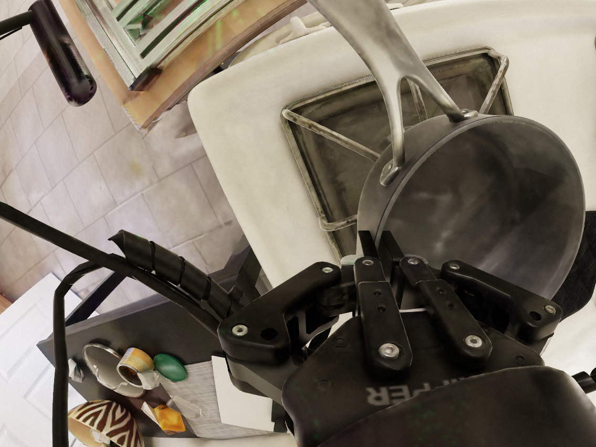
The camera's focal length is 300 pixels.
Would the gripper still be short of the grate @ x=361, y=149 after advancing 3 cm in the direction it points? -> yes
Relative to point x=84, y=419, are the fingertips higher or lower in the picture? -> higher
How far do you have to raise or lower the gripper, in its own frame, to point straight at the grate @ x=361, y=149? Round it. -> 5 cm up
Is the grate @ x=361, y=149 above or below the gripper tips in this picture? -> above
